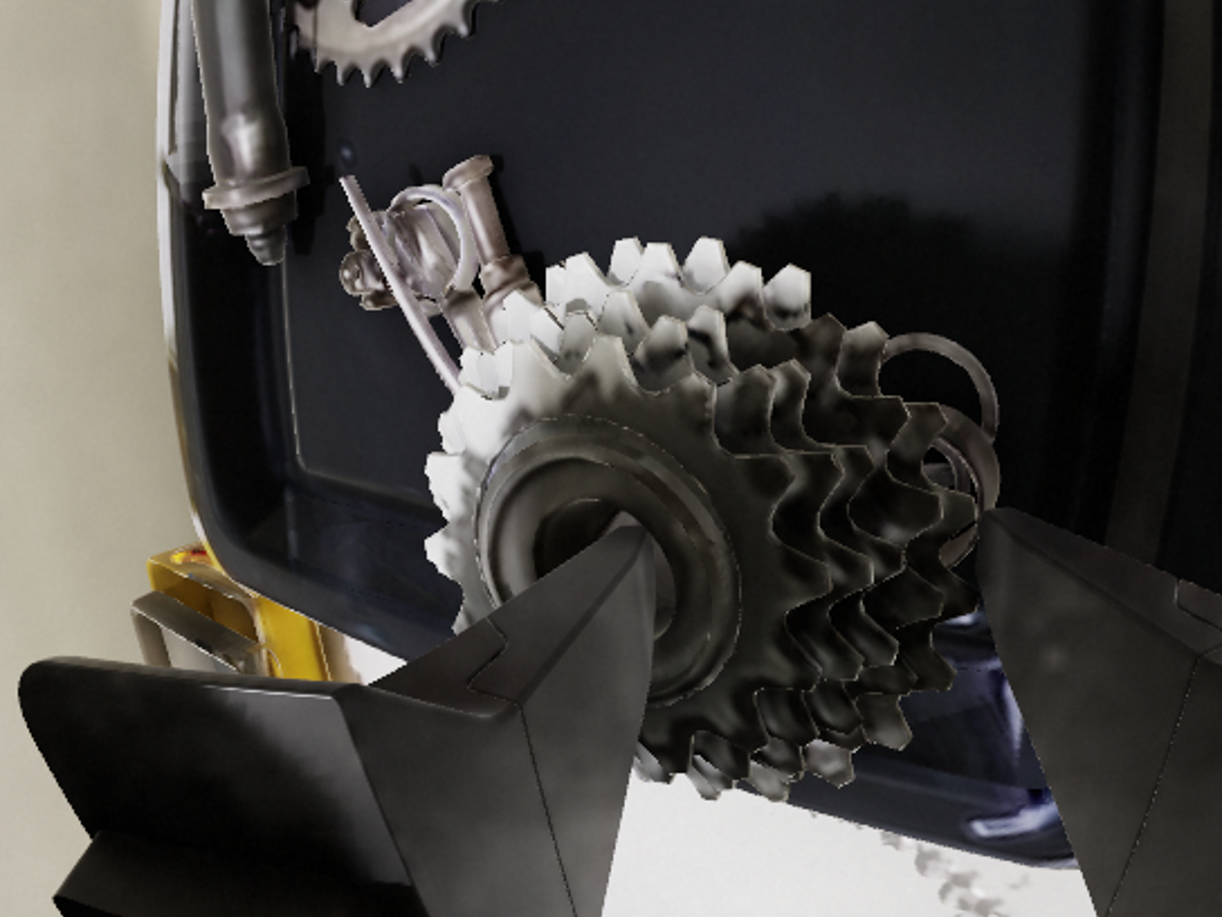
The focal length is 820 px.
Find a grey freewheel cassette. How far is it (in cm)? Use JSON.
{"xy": [670, 360], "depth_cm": 10.2}
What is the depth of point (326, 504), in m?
0.25
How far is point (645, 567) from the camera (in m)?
0.10
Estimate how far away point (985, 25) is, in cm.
14.1
